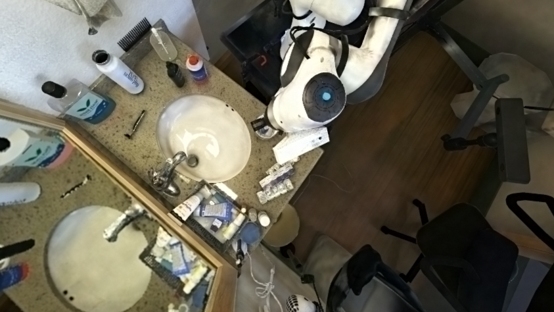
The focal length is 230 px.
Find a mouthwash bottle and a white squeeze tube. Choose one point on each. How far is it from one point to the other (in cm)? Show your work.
Mouthwash bottle: pixel (94, 108), depth ≈ 84.3 cm
White squeeze tube: pixel (190, 205), depth ≈ 81.0 cm
Difference across the image ≈ 50.6 cm
Depth difference = 84.3 − 81.0 = 3.3 cm
Total distance = √(difference across the image² + depth difference²) = √(50.6² + 3.3²) = 50.7 cm
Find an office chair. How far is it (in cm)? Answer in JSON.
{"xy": [469, 256], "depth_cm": 125.9}
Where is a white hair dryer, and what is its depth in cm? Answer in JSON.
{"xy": [296, 307], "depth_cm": 78.3}
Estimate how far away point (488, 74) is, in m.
1.549
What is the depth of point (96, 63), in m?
0.721
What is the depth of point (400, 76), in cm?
202.7
